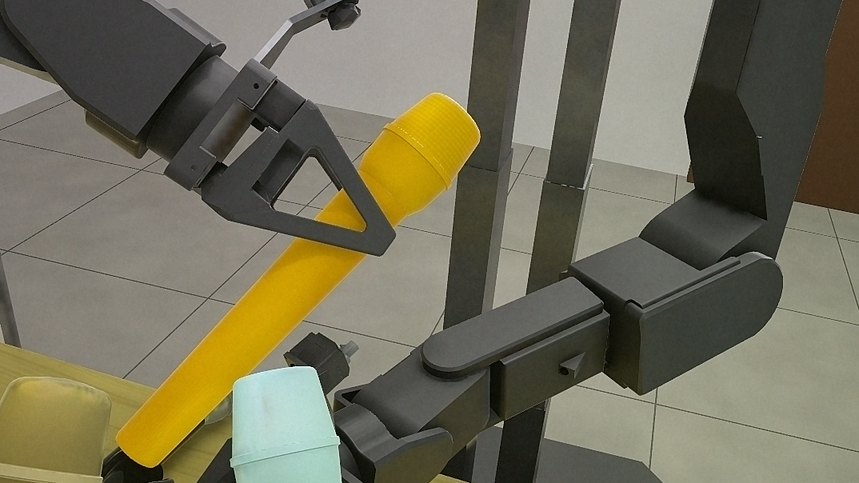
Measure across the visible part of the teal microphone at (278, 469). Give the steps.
True size ≈ 4.1 cm
Edges: (234, 472), (339, 467)
Apparent size = √((339 - 234)² + (472 - 467)²) = 105 px
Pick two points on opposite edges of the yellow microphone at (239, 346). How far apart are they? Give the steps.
True size ≈ 2.8 cm
Edges: (217, 324), (257, 364)
Apparent size = √((257 - 217)² + (364 - 324)²) = 57 px
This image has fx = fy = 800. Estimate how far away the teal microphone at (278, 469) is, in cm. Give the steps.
Distance = focal length × true size / apparent size = 800 × 4.1 / 105 = 31.2 cm
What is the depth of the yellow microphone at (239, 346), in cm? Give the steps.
Distance = focal length × true size / apparent size = 800 × 2.8 / 57 = 39.3 cm
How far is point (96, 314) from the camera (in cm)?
200.6
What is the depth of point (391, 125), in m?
0.411
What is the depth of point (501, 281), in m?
2.381
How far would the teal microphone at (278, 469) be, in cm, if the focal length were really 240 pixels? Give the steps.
Distance = focal length × true size / apparent size = 240 × 4.1 / 105 = 9.4 cm
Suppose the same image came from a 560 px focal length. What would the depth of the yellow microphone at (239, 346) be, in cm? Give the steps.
Distance = focal length × true size / apparent size = 560 × 2.8 / 57 = 27.5 cm
